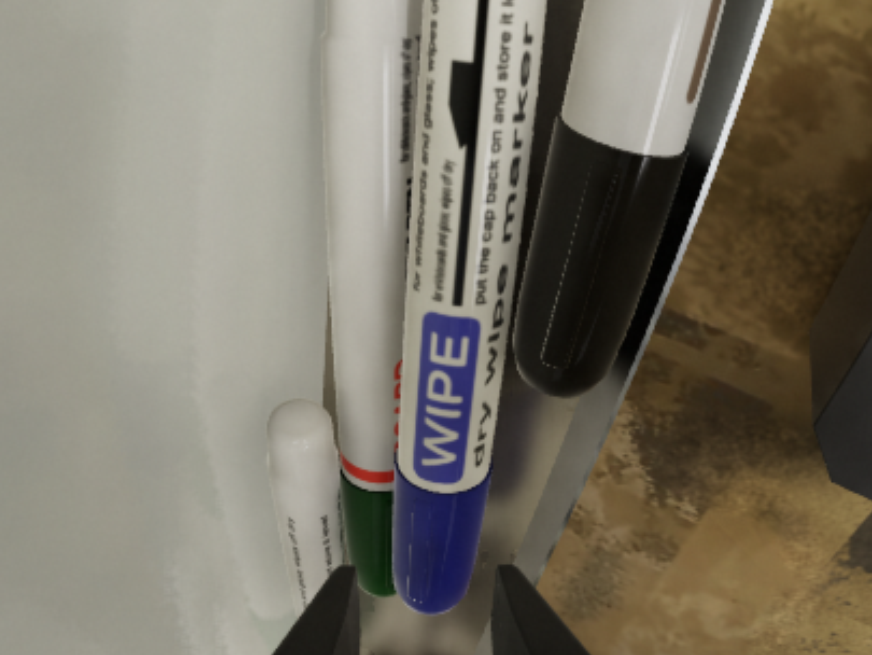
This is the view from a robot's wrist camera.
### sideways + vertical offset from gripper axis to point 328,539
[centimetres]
2.1 cm to the left; 2.2 cm down

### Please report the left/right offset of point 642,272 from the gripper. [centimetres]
3.1 cm to the right

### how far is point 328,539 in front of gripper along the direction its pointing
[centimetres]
about 3.9 cm

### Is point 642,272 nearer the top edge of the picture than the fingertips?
yes

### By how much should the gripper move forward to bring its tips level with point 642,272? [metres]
about 0.012 m

